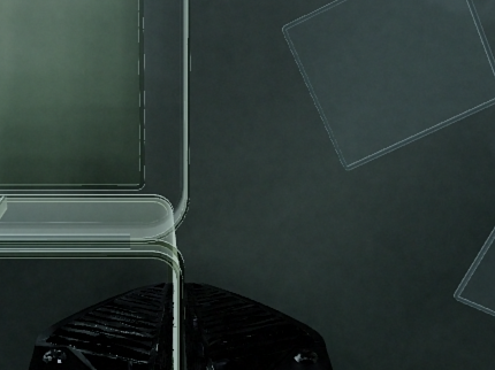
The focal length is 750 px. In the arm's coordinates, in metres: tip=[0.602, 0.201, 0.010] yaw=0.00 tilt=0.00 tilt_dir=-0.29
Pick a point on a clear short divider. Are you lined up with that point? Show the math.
Clear short divider: pixel (360, 54)
Where the gripper would land: (177, 251)
Error right in the picture ≈ 0.053 m
Error up in the picture ≈ 0.062 m
Picture right, in the arm's axes = (cos(yaw), sin(yaw)) = (cos(0.00), sin(0.00)) = (1.000, 0.000)
Picture up, in the arm's axes = (-sin(yaw), cos(yaw)) = (0.000, 1.000)
Move = error right × picture right + error up × picture up = 0.053 × (1.000, 0.000) + 0.062 × (0.000, 1.000) = (0.053, 0.062) m
Goal = tip + move = (0.602, 0.201) + (0.053, 0.062) = (0.655, 0.263) m
Length of the move = √(0.053² + 0.062²) = 0.082 m
Lined up (within 0.02 m)? 0.082 ≥ 0.02, so no
